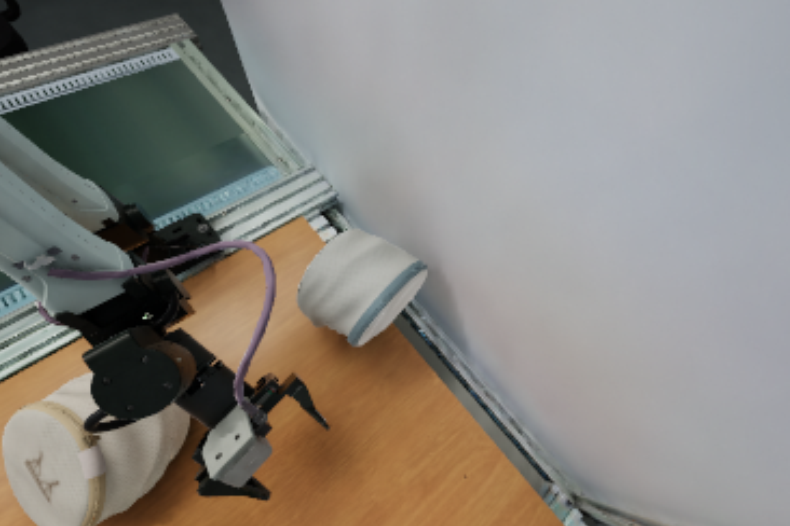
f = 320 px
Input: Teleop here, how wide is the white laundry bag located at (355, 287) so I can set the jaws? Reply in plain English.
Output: To fit around the white laundry bag located at (355, 287), the fingers should spread 149mm.
